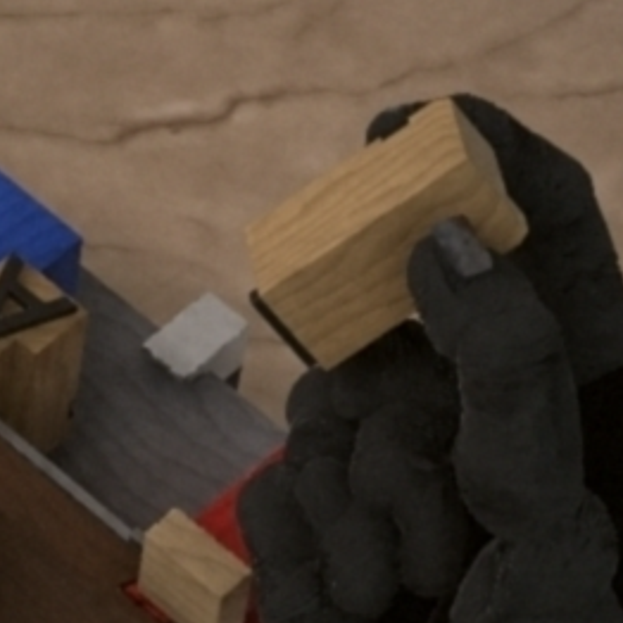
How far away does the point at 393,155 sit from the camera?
97.8 cm

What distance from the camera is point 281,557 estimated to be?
100.3cm

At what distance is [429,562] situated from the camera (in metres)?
0.992

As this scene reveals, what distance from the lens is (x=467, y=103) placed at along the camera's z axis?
100.3 cm

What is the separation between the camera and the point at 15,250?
1.140 meters

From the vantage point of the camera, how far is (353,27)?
1428 mm

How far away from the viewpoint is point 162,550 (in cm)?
106.8

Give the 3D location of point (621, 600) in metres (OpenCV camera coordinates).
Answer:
(0.064, 0.059, 0.994)

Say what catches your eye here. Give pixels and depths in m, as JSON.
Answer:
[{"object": "rail", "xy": [65, 579], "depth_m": 1.095}, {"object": "light wooden block", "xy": [189, 569], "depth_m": 1.065}]

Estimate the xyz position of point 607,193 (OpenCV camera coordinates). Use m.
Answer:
(0.086, -0.034, 1.402)

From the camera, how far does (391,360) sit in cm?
99.4
